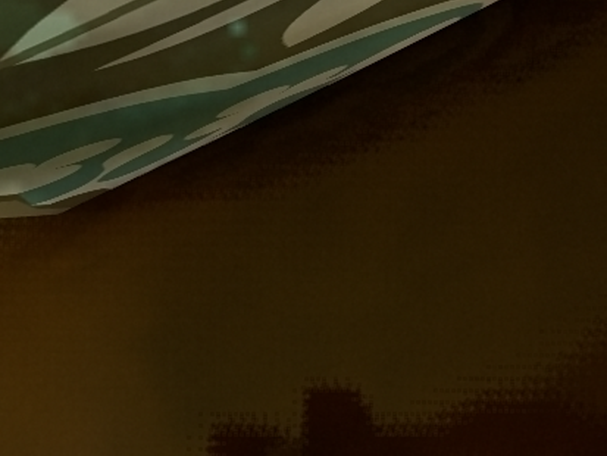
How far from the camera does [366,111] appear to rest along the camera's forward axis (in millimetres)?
116

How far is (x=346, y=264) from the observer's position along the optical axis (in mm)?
117

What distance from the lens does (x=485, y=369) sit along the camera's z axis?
0.115m

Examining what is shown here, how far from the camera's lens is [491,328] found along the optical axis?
11.5 centimetres

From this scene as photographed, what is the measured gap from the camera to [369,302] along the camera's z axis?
0.117m

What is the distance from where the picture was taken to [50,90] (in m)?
0.062

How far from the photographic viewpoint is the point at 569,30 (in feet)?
0.368

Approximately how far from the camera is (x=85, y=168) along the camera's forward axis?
9.7 centimetres

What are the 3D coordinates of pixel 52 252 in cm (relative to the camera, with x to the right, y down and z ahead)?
(-2.6, 0.3, 12.3)

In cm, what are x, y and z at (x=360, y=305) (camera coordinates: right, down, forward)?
(0.6, 0.8, 11.7)

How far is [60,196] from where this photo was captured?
4.29 inches
